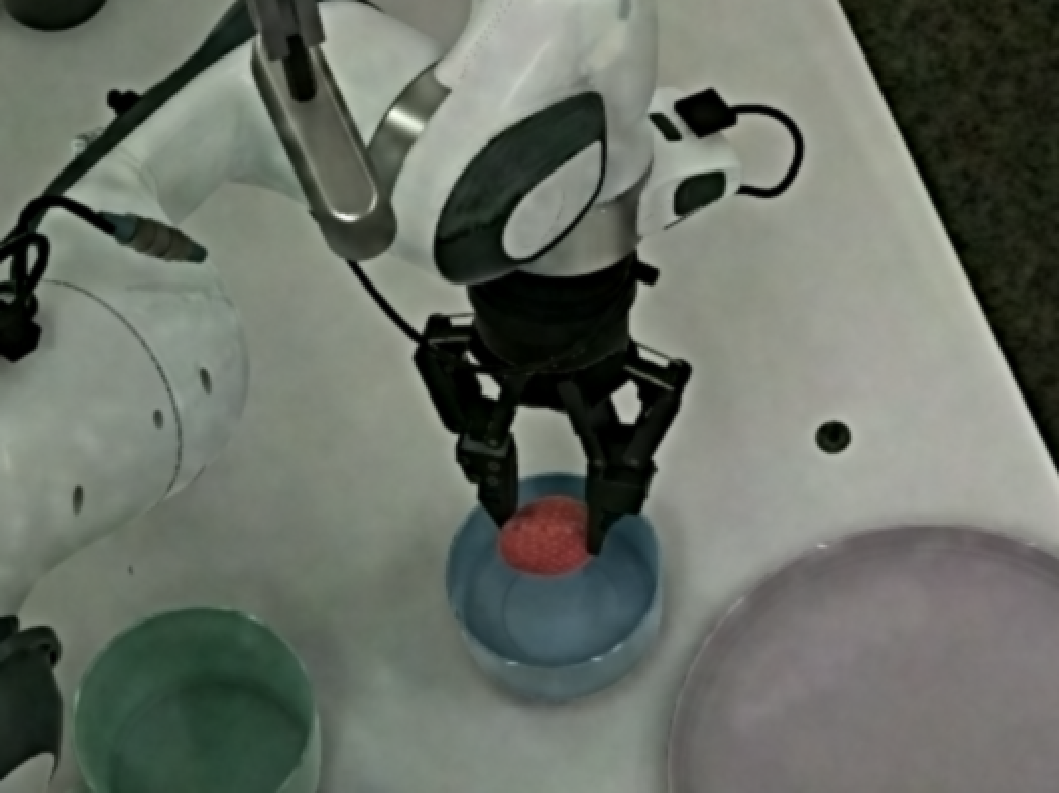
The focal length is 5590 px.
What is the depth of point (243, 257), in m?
3.06
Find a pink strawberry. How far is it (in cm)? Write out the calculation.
Location: (545, 529)
Edges: (539, 498), (548, 577)
Size in pixels = √((548 − 539)² + (577 − 498)²) = 80 px
Real size ≈ 4.1 cm
Depth = focal length × real size ÷ size in pixels = 5590 × 4.1 ÷ 80 = 286.5 cm
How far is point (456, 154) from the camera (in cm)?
249.3
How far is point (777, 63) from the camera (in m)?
3.11
